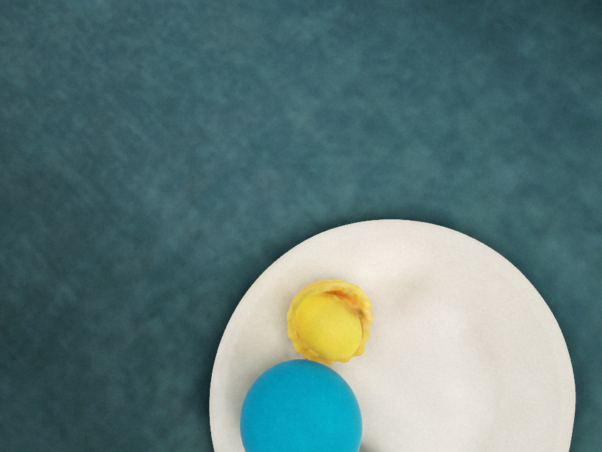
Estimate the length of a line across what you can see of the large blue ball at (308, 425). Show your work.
Physical size ≈ 6.0 cm
Edge pixels: (239, 425), (362, 425)
Size in pixels = 362 - 239 = 123 px
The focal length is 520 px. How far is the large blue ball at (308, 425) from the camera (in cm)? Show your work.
Depth = focal length * physical size / size in pixels = 520 * 6.0 / 123 = 25.4 cm
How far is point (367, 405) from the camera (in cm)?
29.5
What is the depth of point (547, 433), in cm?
28.3
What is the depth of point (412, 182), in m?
0.302
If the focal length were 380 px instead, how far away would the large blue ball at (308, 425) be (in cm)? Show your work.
Depth = focal length * physical size / size in pixels = 380 * 6.0 / 123 = 18.5 cm
